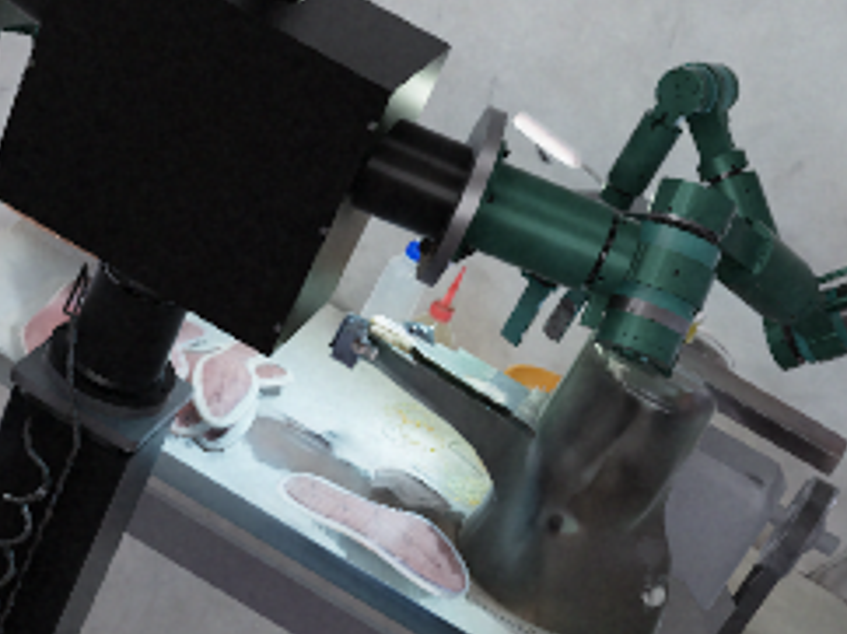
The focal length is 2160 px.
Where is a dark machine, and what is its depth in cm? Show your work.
Location: (624, 492)
Opposite edges: (343, 318), (743, 556)
Size in pixels = √((743 - 343)² + (556 - 318)²) = 465 px
Physical size ≈ 53.6 cm
Distance = focal length × physical size / size in pixels = 2160 × 53.6 / 465 = 249.0 cm
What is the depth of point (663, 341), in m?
1.919
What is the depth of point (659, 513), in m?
2.439
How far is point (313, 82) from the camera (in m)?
1.848
